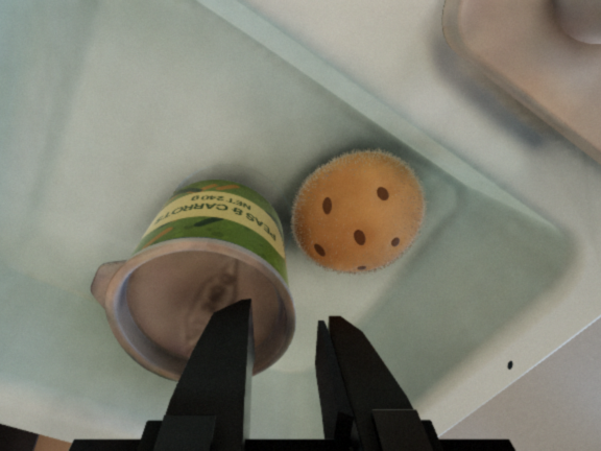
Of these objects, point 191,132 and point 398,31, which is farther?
point 191,132

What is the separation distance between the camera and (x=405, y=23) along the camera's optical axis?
8.0 cm

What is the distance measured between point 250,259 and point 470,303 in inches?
4.00

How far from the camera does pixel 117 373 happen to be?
157 mm

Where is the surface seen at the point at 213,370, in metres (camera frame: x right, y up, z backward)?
(-0.022, -0.036, -0.083)

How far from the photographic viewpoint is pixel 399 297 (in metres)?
0.184

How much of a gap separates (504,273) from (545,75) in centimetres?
8.5

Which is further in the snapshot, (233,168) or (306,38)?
(233,168)

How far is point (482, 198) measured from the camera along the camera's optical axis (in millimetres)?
155

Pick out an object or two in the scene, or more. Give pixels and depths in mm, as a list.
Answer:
- orange-brown cookie [375,227]: 135 mm
- green can [178,216]: 118 mm

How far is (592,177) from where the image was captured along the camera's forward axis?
0.341 feet

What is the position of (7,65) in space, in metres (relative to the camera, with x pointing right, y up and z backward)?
(-0.101, 0.055, -0.108)

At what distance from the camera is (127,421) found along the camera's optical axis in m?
0.145

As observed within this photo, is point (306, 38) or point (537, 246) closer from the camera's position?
point (306, 38)

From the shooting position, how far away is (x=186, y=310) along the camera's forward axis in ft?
0.394

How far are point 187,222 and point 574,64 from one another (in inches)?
4.38

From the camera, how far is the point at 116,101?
0.134 metres

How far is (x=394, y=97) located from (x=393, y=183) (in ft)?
0.167
